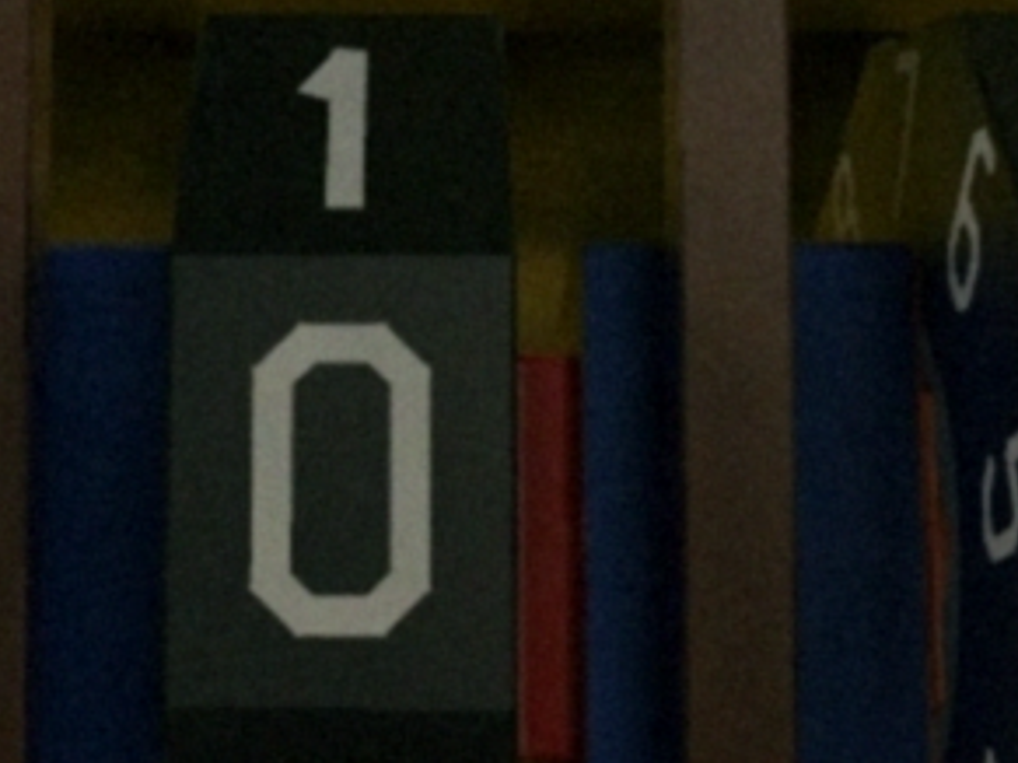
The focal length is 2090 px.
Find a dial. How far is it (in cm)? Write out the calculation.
Location: (299, 274)
Edge pixels: (164, 488), (517, 488)
Span in the image = 517 - 164 = 353 px
Actual span ≈ 1.6 cm
Depth = focal length * actual span / span in the image = 2090 * 1.6 / 353 = 9.5 cm
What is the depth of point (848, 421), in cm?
11.7
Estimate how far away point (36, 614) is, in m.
0.11
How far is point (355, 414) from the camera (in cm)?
9.5
